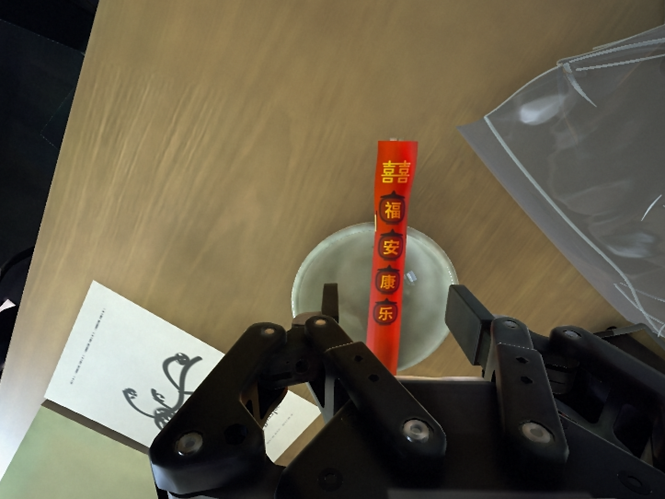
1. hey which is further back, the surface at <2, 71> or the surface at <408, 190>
The surface at <2, 71>
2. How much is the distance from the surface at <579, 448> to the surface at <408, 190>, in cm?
Around 18 centimetres
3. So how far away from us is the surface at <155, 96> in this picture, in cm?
Around 27 centimetres
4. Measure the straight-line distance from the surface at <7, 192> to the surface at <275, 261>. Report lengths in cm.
Around 131 centimetres
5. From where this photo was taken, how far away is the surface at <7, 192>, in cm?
Around 109 centimetres
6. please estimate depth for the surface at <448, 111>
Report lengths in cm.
Around 28 centimetres
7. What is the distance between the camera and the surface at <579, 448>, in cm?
Around 7 centimetres
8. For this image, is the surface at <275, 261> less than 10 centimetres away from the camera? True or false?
False
